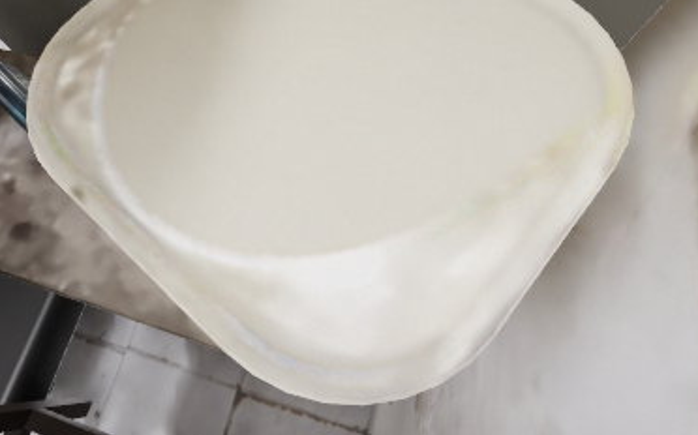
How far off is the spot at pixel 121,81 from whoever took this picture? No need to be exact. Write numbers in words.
Fifteen centimetres

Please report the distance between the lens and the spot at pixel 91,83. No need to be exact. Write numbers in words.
Fifteen centimetres

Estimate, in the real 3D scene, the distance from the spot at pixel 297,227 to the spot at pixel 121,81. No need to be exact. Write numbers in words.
Nine centimetres

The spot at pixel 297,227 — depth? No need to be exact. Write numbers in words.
Thirteen centimetres

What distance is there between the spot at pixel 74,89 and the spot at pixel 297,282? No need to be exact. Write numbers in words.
Eleven centimetres

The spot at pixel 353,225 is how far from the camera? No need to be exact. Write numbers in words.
Fourteen centimetres

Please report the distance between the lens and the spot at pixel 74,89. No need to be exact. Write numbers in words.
Fifteen centimetres

